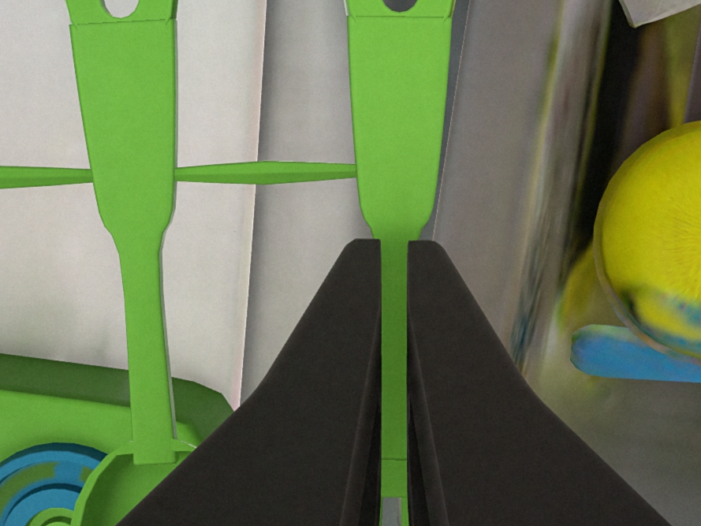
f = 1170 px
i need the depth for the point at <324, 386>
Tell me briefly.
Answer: The point at <324, 386> sits about 8.3 cm away.
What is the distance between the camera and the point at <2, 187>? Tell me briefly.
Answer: I'd say 12.0 cm.
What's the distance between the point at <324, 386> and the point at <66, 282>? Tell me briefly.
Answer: Around 12.4 cm.
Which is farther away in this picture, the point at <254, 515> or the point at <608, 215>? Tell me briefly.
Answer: The point at <608, 215> is the more distant one.
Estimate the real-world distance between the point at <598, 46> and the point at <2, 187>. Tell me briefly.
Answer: Close to 10.8 cm.
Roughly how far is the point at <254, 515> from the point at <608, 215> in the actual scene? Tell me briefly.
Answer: It comes to 13.9 cm.
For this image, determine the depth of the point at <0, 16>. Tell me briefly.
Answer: Approximately 19.3 cm.
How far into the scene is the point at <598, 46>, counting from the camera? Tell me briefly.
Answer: 19.1 cm.
